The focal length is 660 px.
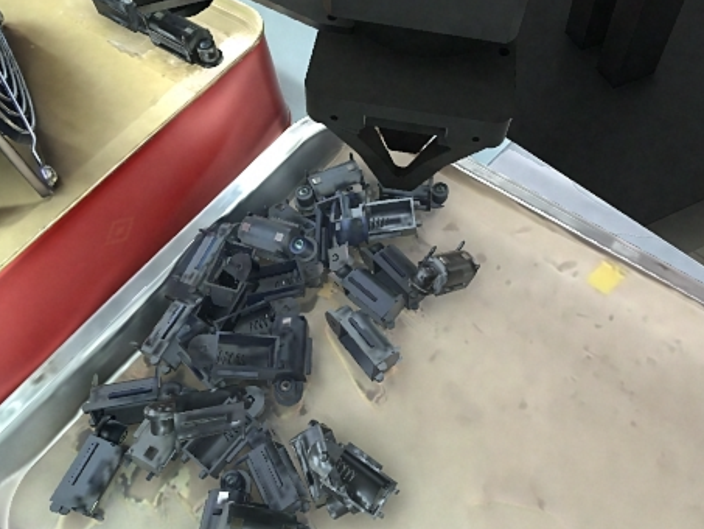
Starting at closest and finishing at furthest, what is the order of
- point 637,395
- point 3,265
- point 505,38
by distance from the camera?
point 505,38 → point 3,265 → point 637,395

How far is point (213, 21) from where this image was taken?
0.32 m

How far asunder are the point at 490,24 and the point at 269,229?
0.492ft

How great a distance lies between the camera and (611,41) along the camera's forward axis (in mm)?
945

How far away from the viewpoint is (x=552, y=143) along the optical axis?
0.95m

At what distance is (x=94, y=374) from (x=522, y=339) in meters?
0.18

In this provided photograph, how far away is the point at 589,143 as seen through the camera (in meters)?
0.94

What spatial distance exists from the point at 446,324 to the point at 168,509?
0.13 m

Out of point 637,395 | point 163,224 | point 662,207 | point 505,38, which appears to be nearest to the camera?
point 505,38

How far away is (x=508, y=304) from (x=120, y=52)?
21.5cm

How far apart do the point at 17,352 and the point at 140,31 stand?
0.15 meters

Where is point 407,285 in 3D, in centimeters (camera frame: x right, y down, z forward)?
(2.5, 0.9, 28.6)

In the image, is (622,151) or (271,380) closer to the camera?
(271,380)

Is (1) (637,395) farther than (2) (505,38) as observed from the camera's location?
Yes

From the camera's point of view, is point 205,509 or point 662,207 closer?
point 205,509

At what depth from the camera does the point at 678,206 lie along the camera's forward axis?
2.893 ft

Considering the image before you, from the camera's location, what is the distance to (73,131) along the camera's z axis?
0.29 meters

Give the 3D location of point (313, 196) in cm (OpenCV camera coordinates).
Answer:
(-1.8, -3.3, 32.7)

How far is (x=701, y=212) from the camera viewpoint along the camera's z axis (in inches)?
36.48

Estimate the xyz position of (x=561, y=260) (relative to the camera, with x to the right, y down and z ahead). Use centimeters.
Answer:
(9.8, -0.2, 29.9)

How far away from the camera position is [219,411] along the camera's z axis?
0.859ft

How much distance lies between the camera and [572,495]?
26.0 centimetres

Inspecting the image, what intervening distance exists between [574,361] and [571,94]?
812 millimetres
